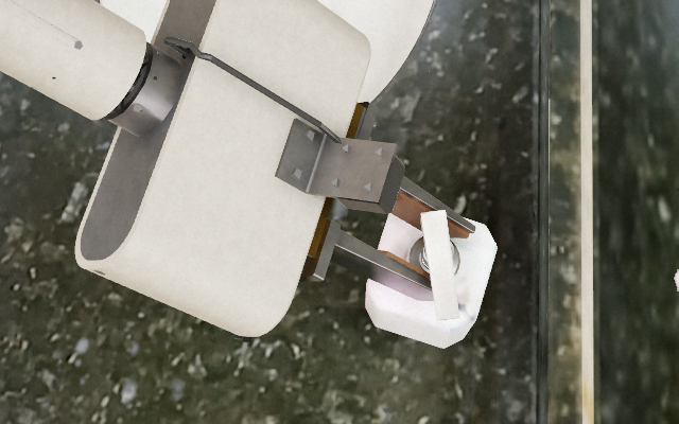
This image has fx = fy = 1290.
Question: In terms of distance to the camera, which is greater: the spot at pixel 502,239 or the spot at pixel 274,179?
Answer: spot at pixel 502,239

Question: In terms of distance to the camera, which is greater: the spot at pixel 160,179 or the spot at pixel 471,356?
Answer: spot at pixel 471,356

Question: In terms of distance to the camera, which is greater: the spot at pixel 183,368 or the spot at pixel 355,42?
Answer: spot at pixel 183,368

